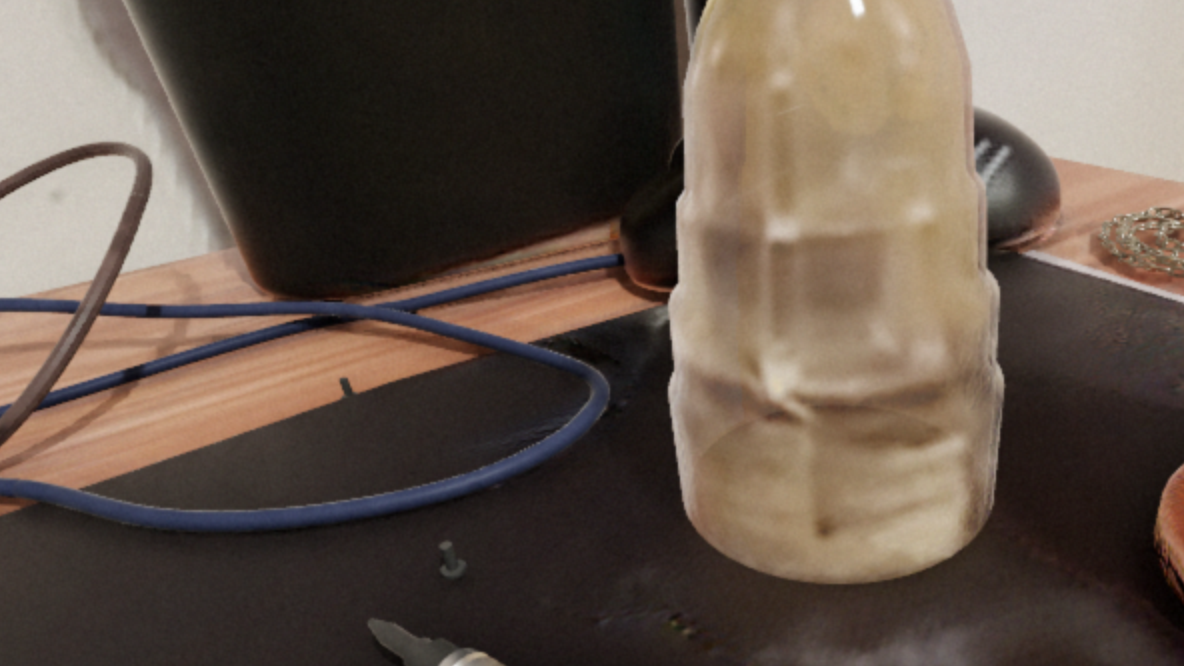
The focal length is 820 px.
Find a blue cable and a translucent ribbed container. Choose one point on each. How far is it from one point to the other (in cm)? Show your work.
Blue cable: at (601, 397), depth ≈ 17.2 cm
Translucent ribbed container: at (817, 153), depth ≈ 9.6 cm
Difference in the image plane ≈ 4.4 cm
Depth difference = 17.2 - 9.6 = 7.6 cm
Straight-line distance = √(difference in the image plane² + depth difference²) = √(4.4² + 7.6²) = 8.8 cm
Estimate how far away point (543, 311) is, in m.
0.23
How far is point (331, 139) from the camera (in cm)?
22.5
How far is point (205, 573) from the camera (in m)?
0.14
